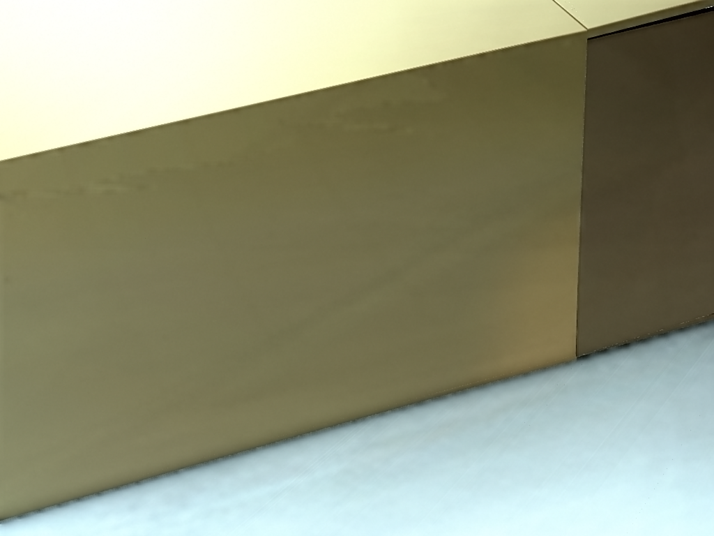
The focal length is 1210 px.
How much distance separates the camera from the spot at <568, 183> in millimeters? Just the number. 334
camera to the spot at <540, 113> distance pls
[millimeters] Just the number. 320
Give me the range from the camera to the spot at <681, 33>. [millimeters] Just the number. 321
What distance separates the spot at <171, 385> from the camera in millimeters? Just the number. 327
